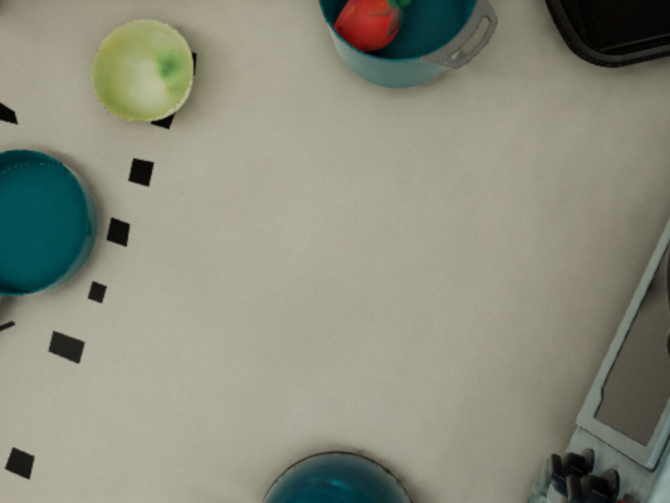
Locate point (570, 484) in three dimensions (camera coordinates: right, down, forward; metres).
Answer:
(0.131, 0.130, 0.403)

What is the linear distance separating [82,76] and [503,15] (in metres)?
0.346

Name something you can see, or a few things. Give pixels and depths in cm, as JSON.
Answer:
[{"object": "teal frying pan", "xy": [38, 221], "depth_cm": 59.4}, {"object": "pale green bowl", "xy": [160, 60], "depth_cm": 59.4}]

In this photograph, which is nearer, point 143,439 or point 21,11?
point 143,439

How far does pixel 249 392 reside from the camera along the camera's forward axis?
567 mm

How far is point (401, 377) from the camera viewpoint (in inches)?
21.94

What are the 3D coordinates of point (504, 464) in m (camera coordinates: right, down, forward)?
(0.128, 0.160, 0.544)

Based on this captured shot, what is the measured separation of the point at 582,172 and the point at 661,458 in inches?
10.44

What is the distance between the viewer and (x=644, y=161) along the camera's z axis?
0.555 meters

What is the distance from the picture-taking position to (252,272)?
576mm

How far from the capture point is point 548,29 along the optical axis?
1.874 ft

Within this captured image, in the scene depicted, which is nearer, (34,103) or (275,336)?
(275,336)

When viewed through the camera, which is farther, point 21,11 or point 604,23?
point 21,11

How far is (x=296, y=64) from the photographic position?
588 millimetres

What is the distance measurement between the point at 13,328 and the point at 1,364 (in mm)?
29

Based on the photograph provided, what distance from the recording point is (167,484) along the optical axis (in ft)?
1.860

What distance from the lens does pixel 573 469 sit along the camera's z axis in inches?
17.46

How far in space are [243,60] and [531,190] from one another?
0.253m
